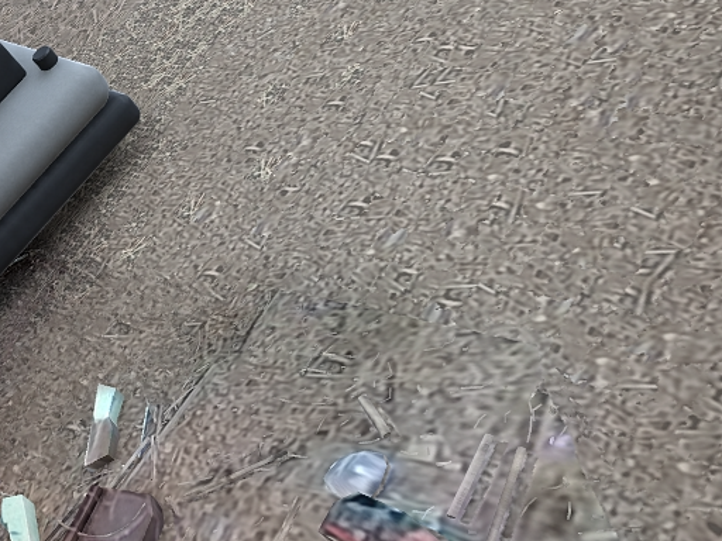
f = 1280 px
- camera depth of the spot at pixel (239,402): 179 cm.
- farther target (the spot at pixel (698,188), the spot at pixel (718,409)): The spot at pixel (698,188).
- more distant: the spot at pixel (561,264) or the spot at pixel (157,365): The spot at pixel (157,365).
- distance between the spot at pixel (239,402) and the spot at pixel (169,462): 13 cm.
